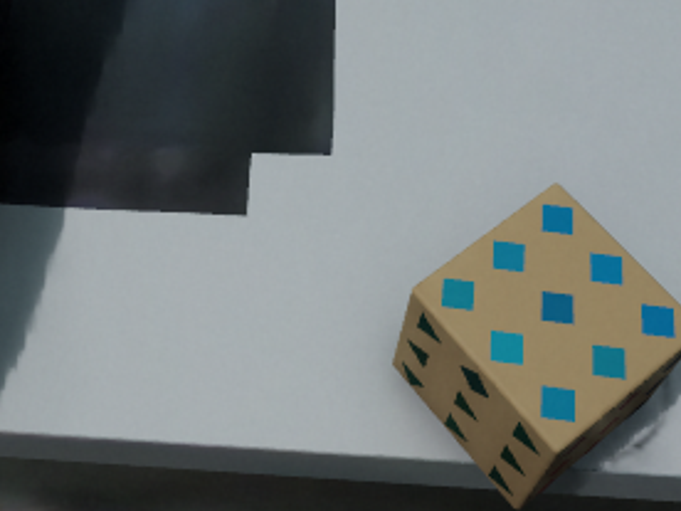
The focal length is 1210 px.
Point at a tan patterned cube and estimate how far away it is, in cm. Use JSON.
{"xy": [544, 369], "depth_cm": 32.4}
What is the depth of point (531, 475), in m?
0.33
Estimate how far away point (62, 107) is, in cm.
43.6
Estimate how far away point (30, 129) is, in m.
0.43
